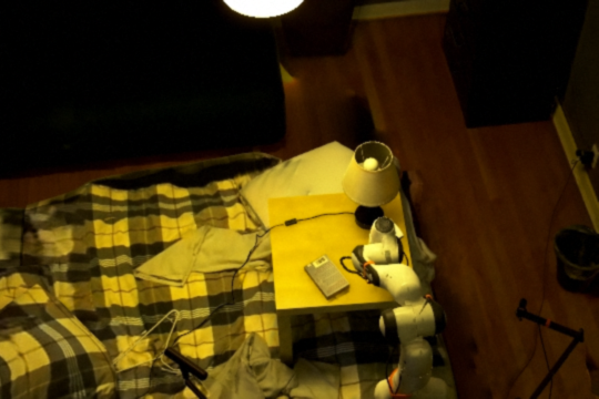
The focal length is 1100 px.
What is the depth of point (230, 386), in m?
4.497
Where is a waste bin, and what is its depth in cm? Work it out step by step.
Position in the image: (582, 255)
Edges: (576, 223), (576, 292)
Span in the image = 292 - 223 = 69 px
Actual span: about 34.4 cm
Distance from the camera = focal length * actual span / span in the image = 1100 * 34.4 / 69 = 548.4 cm
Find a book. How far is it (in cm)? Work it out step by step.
Position in the image: (328, 285)
Edges: (316, 285), (338, 268)
Span in the image = sqrt((338 - 316)^2 + (285 - 268)^2) = 28 px
Actual span: about 11.2 cm
Distance from the camera = focal length * actual span / span in the image = 1100 * 11.2 / 28 = 440.0 cm
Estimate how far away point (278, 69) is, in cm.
584.0
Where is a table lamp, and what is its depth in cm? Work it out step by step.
Position in the image: (361, 192)
Edges: (345, 192), (398, 177)
Span in the image = sqrt((398 - 345)^2 + (192 - 177)^2) = 55 px
Actual span: about 21.5 cm
Distance from the camera = focal length * actual span / span in the image = 1100 * 21.5 / 55 = 430.0 cm
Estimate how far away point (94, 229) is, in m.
5.063
